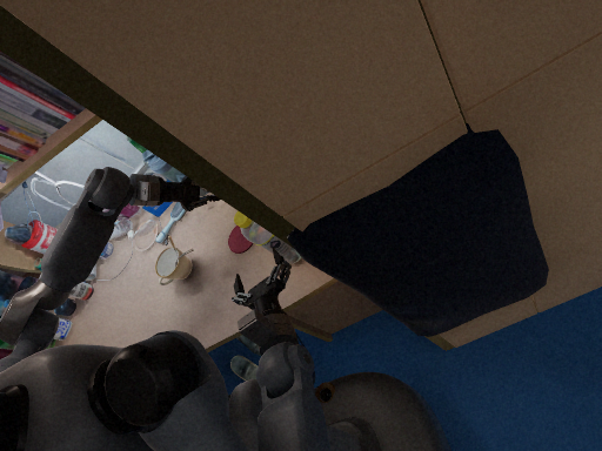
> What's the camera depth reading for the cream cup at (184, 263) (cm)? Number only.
130.8
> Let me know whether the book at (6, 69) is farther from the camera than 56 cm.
Yes
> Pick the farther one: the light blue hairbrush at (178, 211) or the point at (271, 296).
light blue hairbrush at (178, 211)
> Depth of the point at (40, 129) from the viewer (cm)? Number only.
107.3
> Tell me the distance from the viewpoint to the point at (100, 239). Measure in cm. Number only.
103.5
